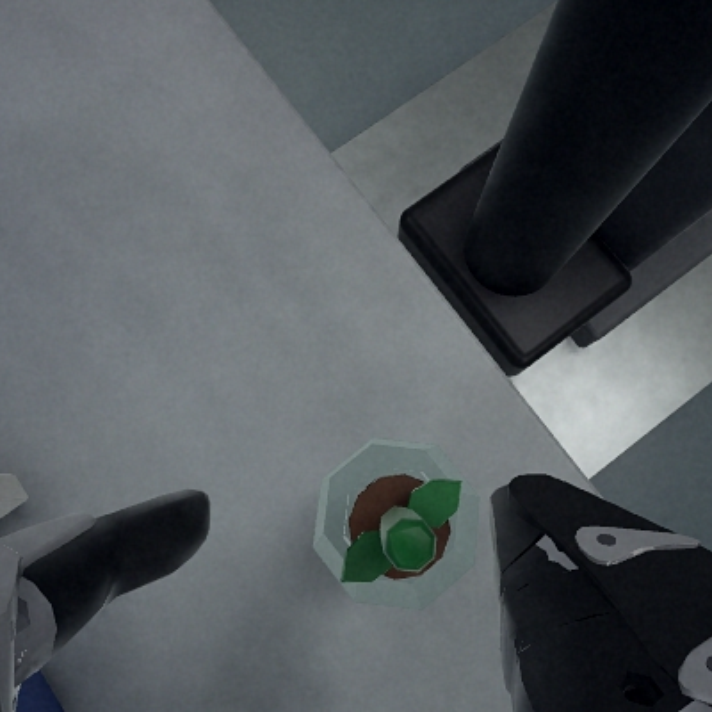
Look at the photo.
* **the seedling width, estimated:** 0.026 m
